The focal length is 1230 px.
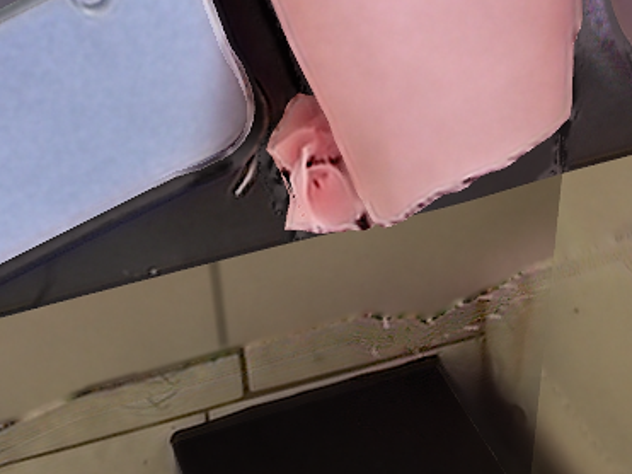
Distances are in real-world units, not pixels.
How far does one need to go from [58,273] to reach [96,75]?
2.47 inches

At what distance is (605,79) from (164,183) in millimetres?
124

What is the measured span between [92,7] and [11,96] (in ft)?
0.086

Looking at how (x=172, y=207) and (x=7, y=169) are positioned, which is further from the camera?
(x=172, y=207)

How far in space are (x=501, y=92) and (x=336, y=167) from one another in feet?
0.138

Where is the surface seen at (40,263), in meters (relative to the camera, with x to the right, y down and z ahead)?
(-0.068, 0.007, 0.303)

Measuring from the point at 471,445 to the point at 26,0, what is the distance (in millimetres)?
1147

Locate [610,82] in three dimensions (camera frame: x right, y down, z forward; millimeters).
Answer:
(81, -42, 335)

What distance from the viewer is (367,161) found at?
269 millimetres

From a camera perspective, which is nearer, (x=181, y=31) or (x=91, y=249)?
(x=181, y=31)

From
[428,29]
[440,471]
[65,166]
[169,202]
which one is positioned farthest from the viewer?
[440,471]

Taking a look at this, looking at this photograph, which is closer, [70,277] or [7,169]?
[7,169]

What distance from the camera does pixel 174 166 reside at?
0.286 metres

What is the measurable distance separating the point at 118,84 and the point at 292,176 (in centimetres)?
4.5

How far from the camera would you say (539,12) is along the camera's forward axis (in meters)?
0.249

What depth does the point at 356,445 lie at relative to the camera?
134.6 centimetres

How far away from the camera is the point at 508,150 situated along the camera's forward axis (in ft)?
0.850

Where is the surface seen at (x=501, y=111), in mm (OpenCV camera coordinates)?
(39, -26, 258)

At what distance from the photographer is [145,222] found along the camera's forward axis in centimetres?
30.7

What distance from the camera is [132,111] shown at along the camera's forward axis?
0.274 metres

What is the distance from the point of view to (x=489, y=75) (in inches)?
10.08

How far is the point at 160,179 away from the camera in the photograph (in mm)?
287

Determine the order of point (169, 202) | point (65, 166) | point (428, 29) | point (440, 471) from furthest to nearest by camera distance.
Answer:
1. point (440, 471)
2. point (169, 202)
3. point (65, 166)
4. point (428, 29)
